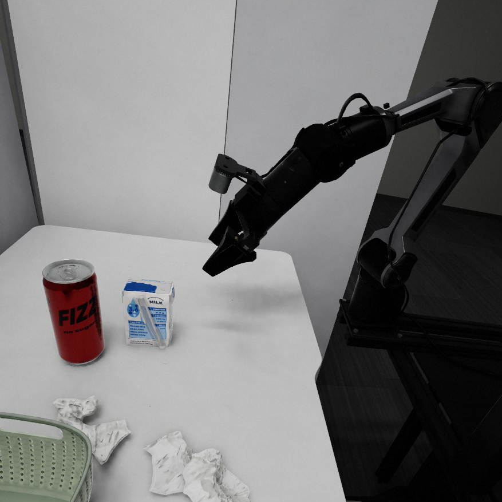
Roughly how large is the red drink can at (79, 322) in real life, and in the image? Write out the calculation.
True span ≈ 14.8 cm
Opposite edges: (65, 259), (88, 362)
Span in pixels = √((88 − 65)² + (362 − 259)²) = 106 px
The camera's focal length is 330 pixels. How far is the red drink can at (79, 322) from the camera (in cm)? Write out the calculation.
Distance from the camera = focal length × true span / span in pixels = 330 × 14.8 / 106 = 46.1 cm
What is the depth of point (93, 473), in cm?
36.0
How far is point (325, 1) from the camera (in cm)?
66.0
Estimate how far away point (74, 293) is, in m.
0.405
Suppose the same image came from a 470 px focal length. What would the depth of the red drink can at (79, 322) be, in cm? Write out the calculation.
Distance from the camera = focal length × true span / span in pixels = 470 × 14.8 / 106 = 65.6 cm
